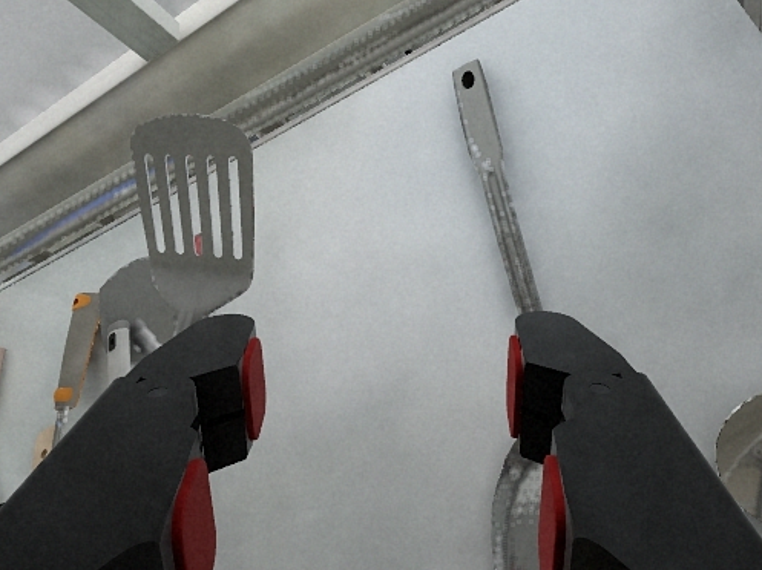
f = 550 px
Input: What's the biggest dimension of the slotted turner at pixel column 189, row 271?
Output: Roughly 4.1 in
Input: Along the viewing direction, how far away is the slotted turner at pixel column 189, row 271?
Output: Roughly 12.2 in
